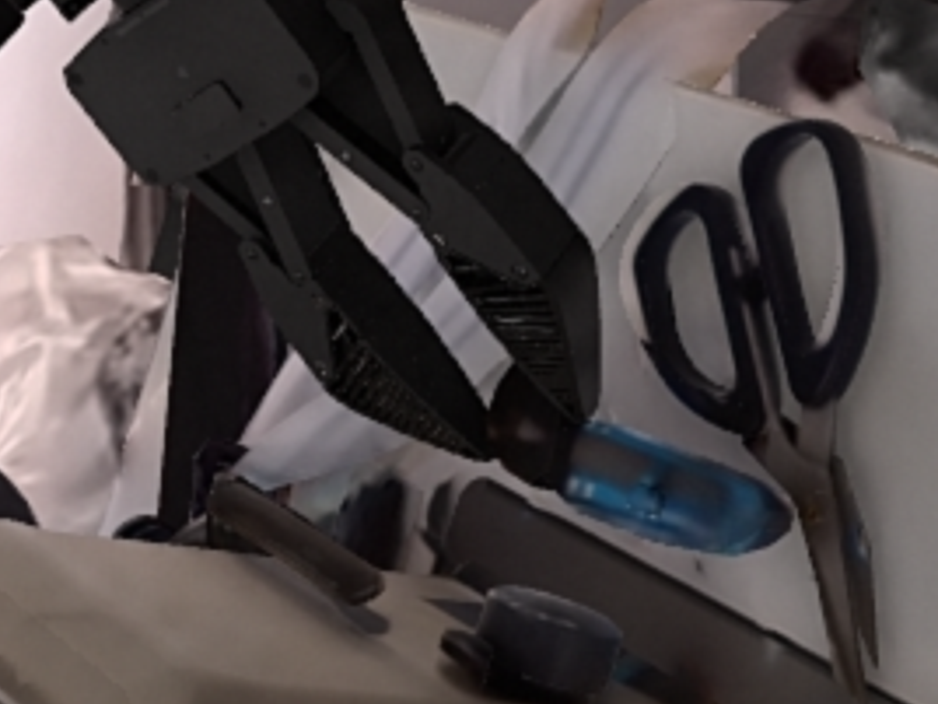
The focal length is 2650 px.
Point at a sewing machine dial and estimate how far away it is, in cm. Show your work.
Pixel: (554, 649)
Opposite edges: (476, 627), (612, 672)
Size in pixels = √((612 - 476)² + (672 - 627)²) = 143 px
Physical size ≈ 3.9 cm
Distance from the camera = focal length · physical size / size in pixels = 2650 · 3.9 / 143 = 72.3 cm
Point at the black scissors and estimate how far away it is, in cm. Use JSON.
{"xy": [834, 541], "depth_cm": 71.8}
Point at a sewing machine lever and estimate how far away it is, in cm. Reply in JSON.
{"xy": [309, 548], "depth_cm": 77.0}
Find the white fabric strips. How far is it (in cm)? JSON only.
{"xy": [677, 33], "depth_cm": 81.4}
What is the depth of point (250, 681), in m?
0.68
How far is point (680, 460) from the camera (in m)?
0.72
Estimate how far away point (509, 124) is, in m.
0.85
